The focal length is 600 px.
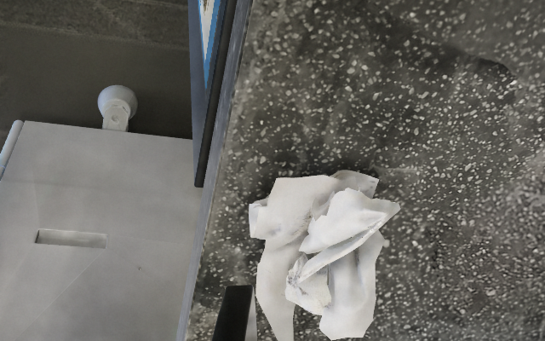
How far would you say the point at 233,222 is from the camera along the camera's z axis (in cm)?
30.1

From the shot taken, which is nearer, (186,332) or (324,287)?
(324,287)

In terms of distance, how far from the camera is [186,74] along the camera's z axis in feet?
3.907

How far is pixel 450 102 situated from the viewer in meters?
0.277

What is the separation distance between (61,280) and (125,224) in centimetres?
15.2

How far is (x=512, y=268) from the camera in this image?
347 millimetres

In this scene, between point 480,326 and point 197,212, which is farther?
point 197,212

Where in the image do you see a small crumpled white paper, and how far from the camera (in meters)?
(344,249), 0.253 meters

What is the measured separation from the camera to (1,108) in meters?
1.178

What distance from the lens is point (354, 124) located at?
0.277 m

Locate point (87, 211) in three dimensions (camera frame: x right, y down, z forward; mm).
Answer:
(-296, 66, 966)

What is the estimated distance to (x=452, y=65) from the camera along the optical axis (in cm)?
26.6

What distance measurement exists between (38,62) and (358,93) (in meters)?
1.005

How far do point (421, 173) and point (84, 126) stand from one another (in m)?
1.036

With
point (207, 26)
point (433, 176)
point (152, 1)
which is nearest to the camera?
point (433, 176)

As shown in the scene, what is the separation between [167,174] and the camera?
1.103 m

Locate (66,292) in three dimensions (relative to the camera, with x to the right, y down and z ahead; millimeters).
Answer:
(-280, 167, 822)

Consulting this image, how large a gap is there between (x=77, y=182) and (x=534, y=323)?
816mm
